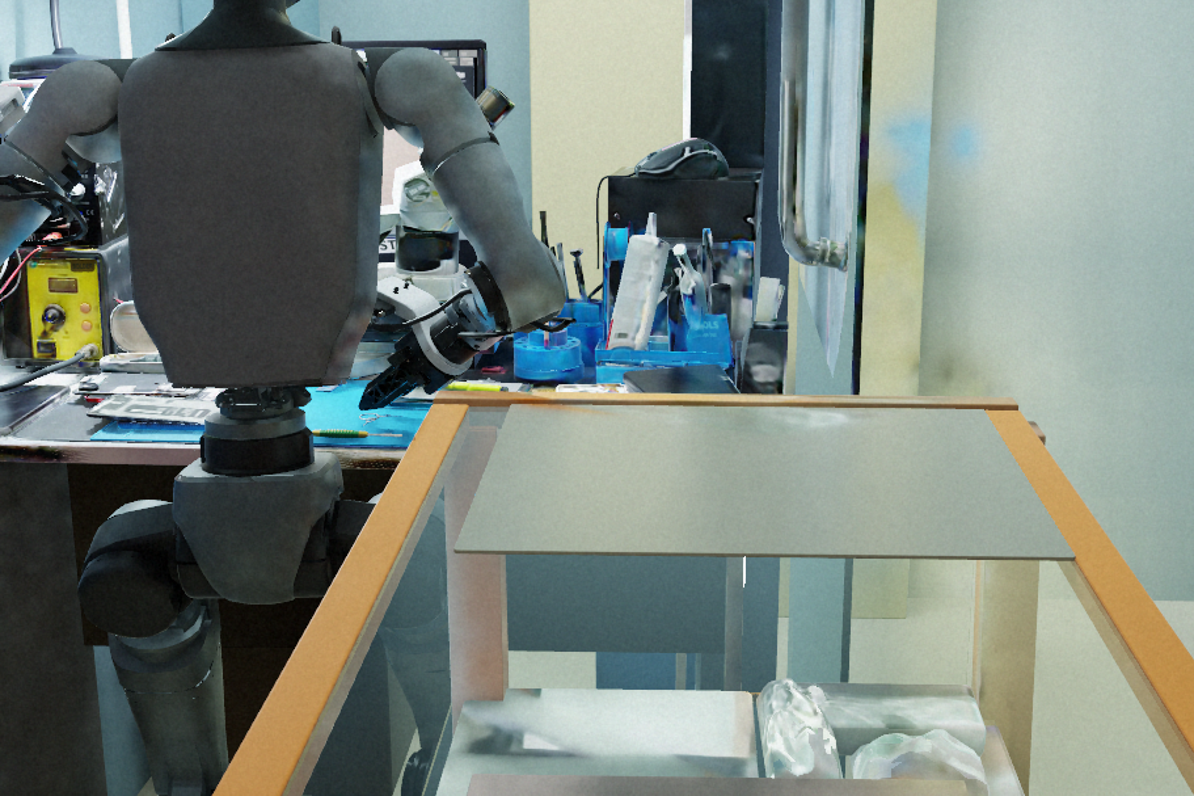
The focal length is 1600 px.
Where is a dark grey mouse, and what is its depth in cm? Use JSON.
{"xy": [678, 160], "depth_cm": 179.6}
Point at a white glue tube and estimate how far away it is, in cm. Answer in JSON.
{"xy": [644, 266], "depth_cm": 174.0}
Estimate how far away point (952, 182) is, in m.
2.80
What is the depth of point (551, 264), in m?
1.32
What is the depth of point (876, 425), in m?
1.15
